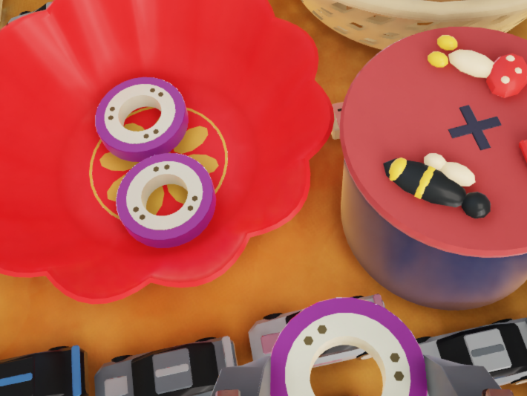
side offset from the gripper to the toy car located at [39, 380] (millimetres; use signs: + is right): -138
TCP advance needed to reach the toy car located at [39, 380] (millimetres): 74
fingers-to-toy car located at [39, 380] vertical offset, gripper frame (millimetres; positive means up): -33
